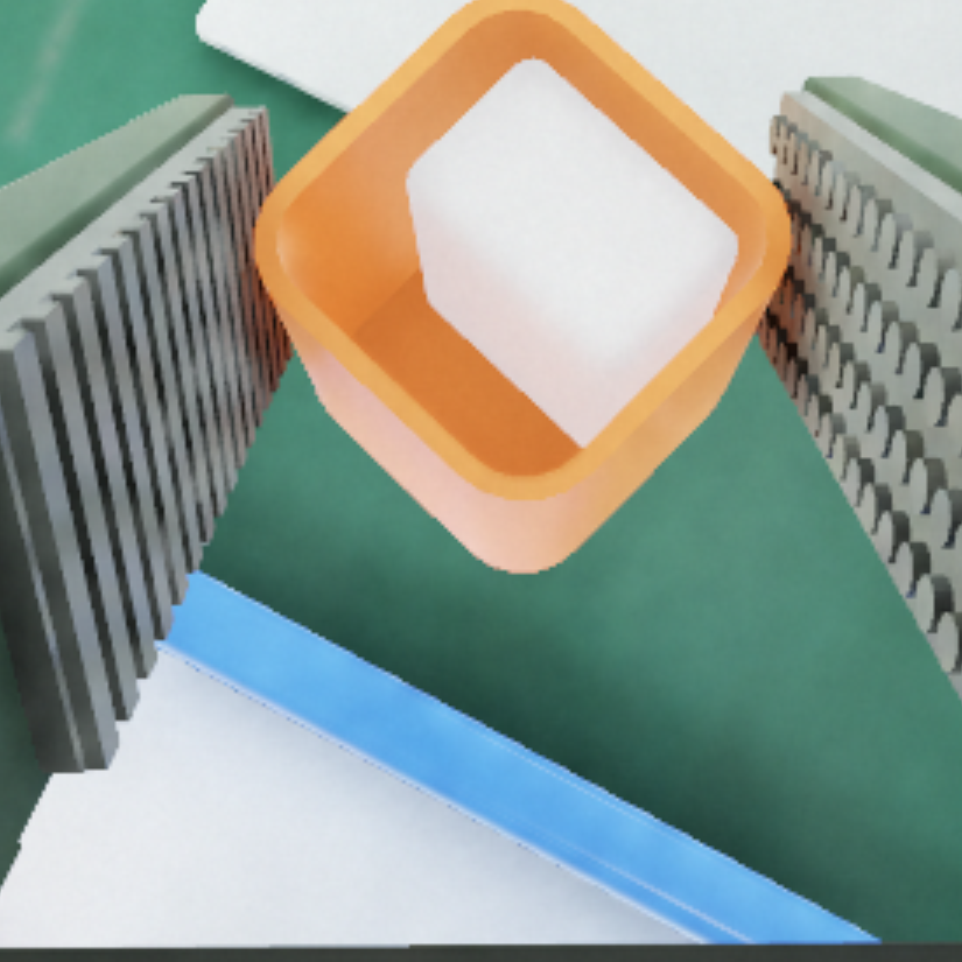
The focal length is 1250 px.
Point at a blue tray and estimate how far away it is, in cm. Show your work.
Location: (250, 652)
Edge pixels: (494, 828), (535, 754)
Apparent size = √((535 − 494)² + (828 − 754)²) = 85 px
Actual size ≈ 1.2 cm
Distance = focal length × actual size ÷ apparent size = 1250 × 1.2 ÷ 85 = 17.6 cm
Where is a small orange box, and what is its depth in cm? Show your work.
Location: (425, 246)
Edge pixels: (353, 438), (686, 105)
Apparent size = √((686 − 353)² + (438 − 105)²) = 471 px
Actual size ≈ 3.9 cm
Distance = focal length × actual size ÷ apparent size = 1250 × 3.9 ÷ 471 = 10.4 cm
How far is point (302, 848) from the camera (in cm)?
18.6
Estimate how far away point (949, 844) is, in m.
0.19
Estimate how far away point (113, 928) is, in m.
0.19
